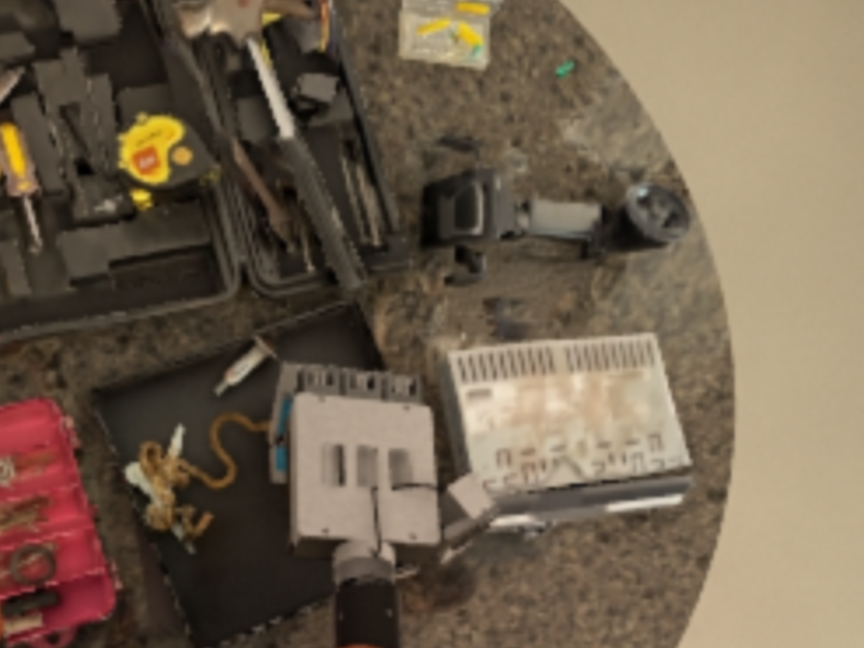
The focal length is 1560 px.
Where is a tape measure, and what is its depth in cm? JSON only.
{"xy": [166, 155], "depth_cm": 119.5}
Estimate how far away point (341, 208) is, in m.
1.29
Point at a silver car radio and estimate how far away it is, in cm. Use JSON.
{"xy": [540, 390], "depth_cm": 130.0}
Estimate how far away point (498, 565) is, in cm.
132.2
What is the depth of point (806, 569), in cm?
226.0
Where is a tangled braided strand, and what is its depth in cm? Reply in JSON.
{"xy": [162, 481], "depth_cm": 121.5}
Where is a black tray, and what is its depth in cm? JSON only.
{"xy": [232, 576], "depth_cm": 123.7}
